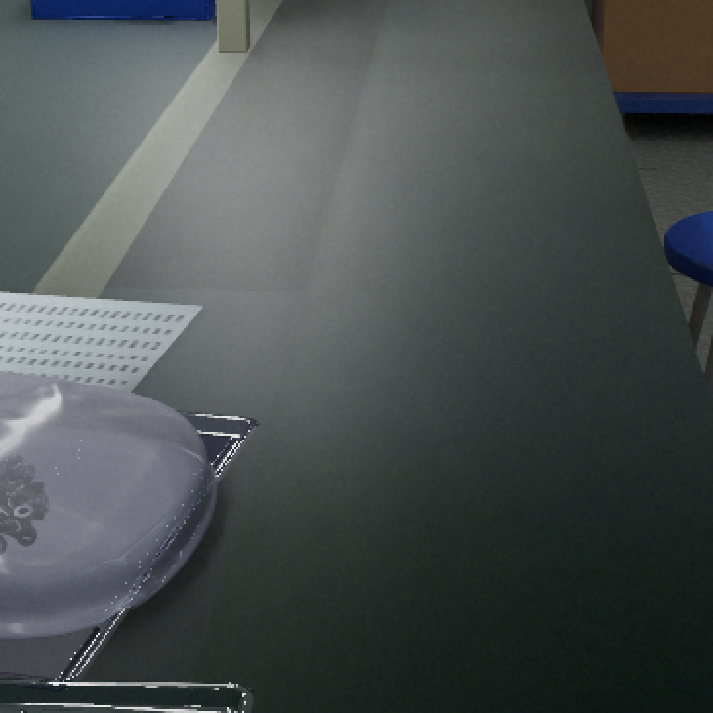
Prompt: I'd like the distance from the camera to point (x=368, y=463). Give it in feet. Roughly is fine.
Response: The camera sees point (x=368, y=463) at a depth of 3 feet.

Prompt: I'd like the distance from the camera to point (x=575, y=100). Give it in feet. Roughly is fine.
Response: The camera sees point (x=575, y=100) at a depth of 5 feet.

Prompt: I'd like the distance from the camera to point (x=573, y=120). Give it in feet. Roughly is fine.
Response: The camera sees point (x=573, y=120) at a depth of 5 feet.

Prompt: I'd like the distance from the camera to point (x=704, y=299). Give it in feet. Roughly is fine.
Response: The camera sees point (x=704, y=299) at a depth of 7 feet.

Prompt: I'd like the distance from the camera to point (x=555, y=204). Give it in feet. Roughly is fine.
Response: The camera sees point (x=555, y=204) at a depth of 4 feet.

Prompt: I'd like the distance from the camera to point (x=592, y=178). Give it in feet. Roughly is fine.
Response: The camera sees point (x=592, y=178) at a depth of 4 feet.

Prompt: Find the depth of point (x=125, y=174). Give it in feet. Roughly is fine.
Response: The photo places point (x=125, y=174) at a depth of 4 feet.

